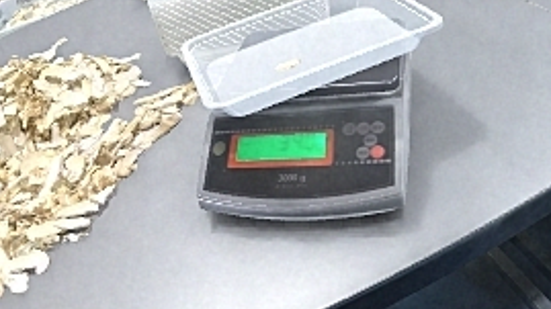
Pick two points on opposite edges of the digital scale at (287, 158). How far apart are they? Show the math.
Actual span ≈ 19.1 cm
Edge pixels: (205, 136), (409, 136)
Span in the image = 409 - 205 = 204 px
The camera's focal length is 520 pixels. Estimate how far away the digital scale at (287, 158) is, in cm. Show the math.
Distance from the camera = focal length × actual span / span in the image = 520 × 19.1 / 204 = 48.7 cm
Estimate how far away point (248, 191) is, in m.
0.457
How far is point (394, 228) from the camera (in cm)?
43.3
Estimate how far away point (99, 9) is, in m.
1.139
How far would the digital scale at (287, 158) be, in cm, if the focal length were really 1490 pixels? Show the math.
Distance from the camera = focal length × actual span / span in the image = 1490 × 19.1 / 204 = 139.5 cm
